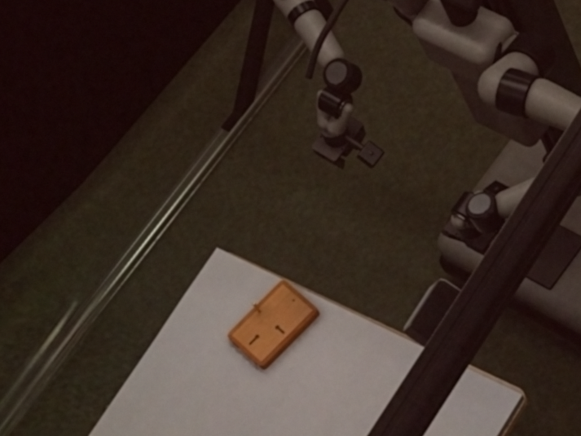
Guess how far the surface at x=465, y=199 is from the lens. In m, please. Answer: Depth: 4.05 meters.
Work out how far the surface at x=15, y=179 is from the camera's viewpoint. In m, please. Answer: It's 5.27 meters away.
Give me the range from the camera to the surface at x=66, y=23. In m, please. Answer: It's about 5.09 meters away.
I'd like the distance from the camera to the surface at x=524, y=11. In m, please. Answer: I'd say 4.22 meters.
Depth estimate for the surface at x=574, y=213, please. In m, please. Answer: 4.82 meters from the camera.
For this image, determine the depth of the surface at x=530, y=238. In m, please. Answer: About 2.53 meters from the camera.
